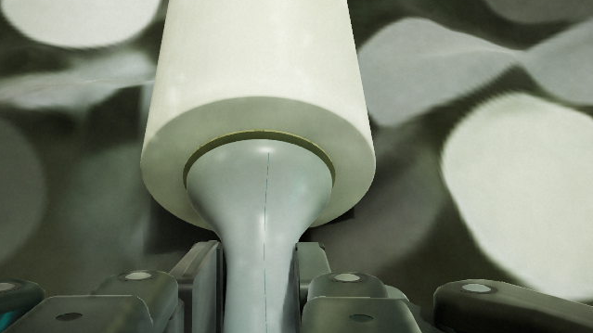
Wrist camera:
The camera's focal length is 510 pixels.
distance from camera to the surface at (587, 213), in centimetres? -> 16.7 cm
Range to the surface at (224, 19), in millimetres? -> 129 mm
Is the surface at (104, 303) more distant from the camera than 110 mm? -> no
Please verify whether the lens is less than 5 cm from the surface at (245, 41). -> no
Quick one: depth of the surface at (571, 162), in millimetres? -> 186 mm
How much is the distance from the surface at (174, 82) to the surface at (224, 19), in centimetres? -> 2.1 cm
